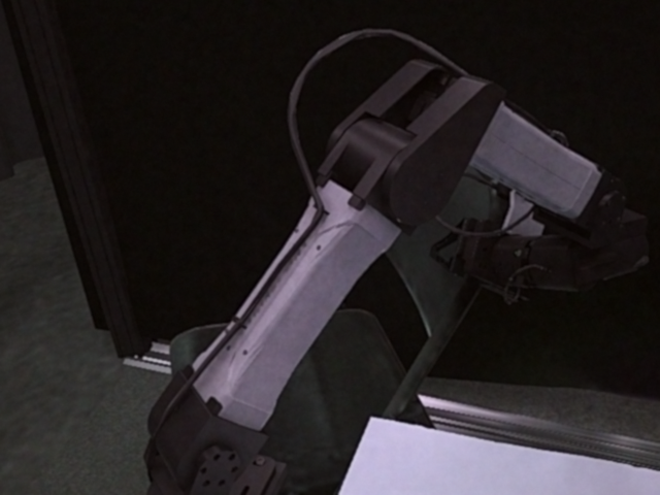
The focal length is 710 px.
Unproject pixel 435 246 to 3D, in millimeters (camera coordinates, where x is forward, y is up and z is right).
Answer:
(876, 1, 130)

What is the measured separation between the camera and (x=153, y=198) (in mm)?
1608

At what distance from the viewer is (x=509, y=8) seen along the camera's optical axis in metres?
1.206

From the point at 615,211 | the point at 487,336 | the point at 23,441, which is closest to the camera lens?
the point at 615,211

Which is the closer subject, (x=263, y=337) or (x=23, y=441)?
(x=263, y=337)

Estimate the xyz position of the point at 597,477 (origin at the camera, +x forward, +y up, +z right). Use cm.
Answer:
(64.8, -21.0, 24.4)

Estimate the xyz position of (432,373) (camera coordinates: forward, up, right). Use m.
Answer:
(1.616, -0.287, 0.233)

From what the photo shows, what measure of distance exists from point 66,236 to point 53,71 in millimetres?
1147

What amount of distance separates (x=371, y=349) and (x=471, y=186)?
37.3 centimetres

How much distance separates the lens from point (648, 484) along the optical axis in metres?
0.638

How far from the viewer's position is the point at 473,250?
0.790 m

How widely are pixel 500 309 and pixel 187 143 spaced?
74.2cm

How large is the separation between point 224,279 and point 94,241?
32.9cm

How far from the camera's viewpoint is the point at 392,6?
1235 mm

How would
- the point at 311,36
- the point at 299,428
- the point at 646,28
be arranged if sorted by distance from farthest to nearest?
1. the point at 311,36
2. the point at 646,28
3. the point at 299,428

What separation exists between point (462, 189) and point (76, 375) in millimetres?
1295

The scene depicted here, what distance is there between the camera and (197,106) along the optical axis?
4.711 ft

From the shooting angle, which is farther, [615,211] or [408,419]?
[408,419]

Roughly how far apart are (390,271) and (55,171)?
31.95 inches

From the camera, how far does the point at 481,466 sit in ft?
2.194

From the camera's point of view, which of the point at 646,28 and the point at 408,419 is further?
the point at 646,28

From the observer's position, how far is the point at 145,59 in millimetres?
1459

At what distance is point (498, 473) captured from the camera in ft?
2.165
